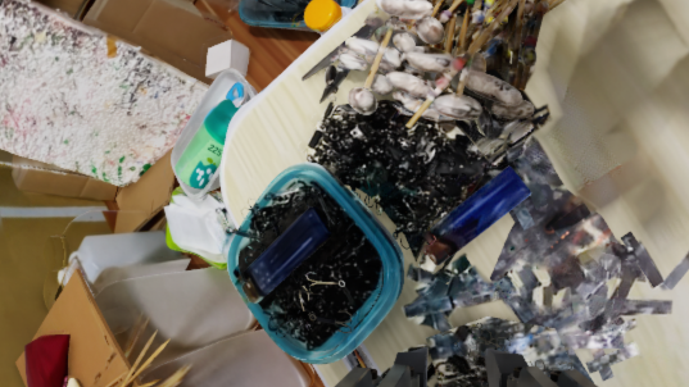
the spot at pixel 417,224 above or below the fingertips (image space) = above
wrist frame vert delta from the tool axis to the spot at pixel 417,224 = 6.2 centimeters up
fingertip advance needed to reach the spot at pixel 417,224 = 10.5 centimeters
